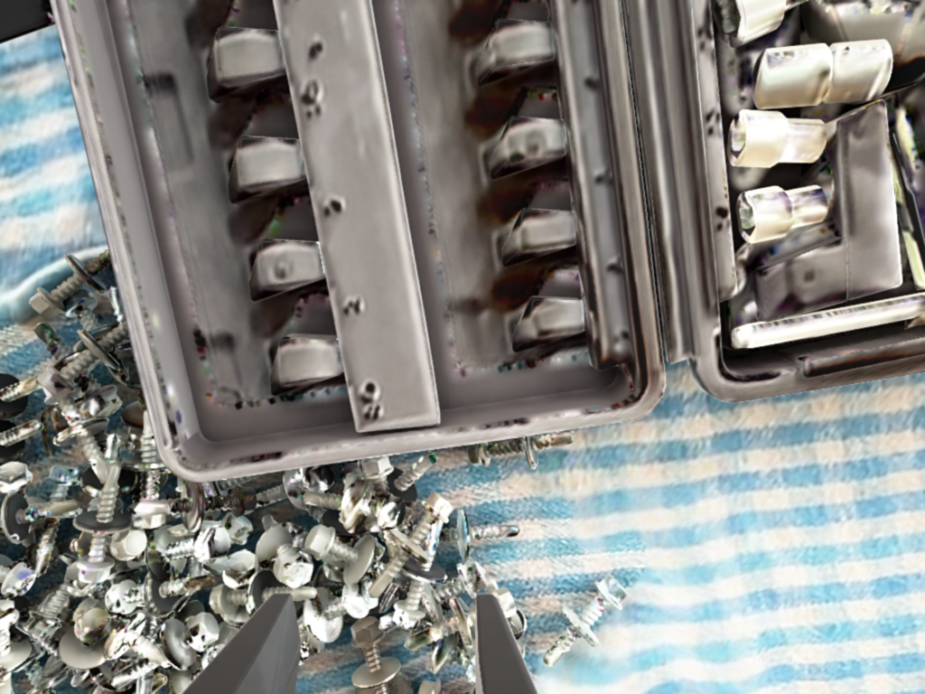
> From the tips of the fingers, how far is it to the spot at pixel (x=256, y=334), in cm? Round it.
Something like 8 cm.
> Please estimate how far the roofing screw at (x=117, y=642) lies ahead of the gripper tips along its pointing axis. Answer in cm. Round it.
Roughly 4 cm ahead of the tips.
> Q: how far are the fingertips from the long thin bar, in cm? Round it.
Estimated at 11 cm.
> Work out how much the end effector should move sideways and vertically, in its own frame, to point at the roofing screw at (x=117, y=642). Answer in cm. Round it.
Move 8 cm to the left and 6 cm down.
